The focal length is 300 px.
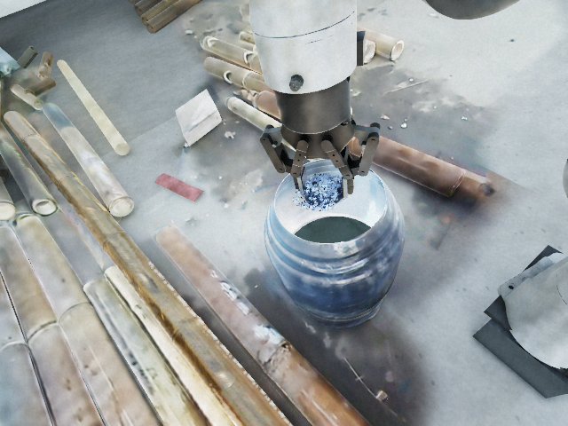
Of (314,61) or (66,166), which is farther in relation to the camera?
(66,166)

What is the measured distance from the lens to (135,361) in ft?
2.135

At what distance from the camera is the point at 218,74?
4.596ft

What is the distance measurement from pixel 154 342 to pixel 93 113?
117.8cm

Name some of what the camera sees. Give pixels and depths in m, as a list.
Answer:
- reddish brown bamboo pole (283, 372): 0.577 m
- long bamboo pole (100, 368): 0.635 m
- block (198, 111): 1.193 m

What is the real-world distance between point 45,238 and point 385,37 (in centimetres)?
148.8

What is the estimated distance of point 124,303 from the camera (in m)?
0.766

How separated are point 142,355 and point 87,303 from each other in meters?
0.233

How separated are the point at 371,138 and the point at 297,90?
10.2 cm

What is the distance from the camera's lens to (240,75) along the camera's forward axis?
1.301 metres

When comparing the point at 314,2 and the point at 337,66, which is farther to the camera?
the point at 337,66

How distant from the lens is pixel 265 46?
238mm

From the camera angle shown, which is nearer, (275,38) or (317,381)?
(275,38)

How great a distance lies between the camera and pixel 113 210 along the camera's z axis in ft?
3.131

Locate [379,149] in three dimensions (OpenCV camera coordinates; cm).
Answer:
(28.8, -19.2, 89.3)

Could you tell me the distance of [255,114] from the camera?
1.129 meters

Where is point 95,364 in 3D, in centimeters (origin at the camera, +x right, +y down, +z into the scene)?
(-41.0, 32.9, 64.2)

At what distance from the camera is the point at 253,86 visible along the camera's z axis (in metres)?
1.265
